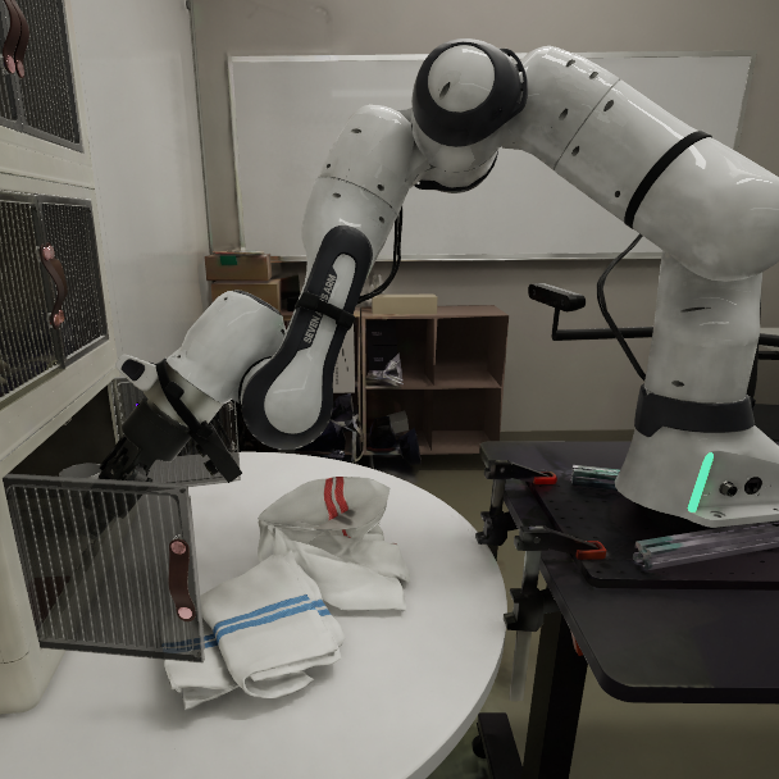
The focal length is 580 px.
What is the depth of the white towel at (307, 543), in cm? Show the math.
Real size ≈ 19.9 cm
Edges: (259, 543), (397, 543)
Size in pixels = 397 − 259 = 138 px
Depth = focal length × real size ÷ size in pixels = 580 × 19.9 ÷ 138 = 83.6 cm
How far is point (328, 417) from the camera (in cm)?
65.5
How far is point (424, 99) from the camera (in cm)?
60.7
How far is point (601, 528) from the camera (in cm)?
76.0
